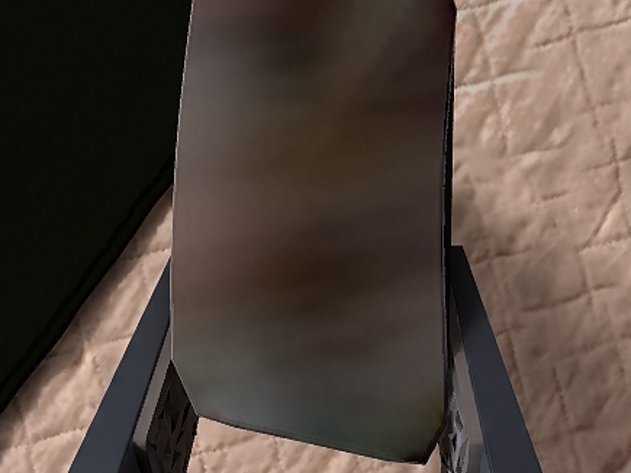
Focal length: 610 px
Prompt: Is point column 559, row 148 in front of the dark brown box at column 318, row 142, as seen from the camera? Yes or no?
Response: No

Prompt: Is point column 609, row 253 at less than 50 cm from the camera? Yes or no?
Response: Yes

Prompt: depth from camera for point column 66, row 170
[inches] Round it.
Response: Approximately 10 in

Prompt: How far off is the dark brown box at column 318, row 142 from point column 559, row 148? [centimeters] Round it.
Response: Approximately 17 cm

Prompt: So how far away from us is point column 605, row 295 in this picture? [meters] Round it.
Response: Approximately 0.24 m

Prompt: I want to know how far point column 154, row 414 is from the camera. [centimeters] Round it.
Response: Approximately 9 cm

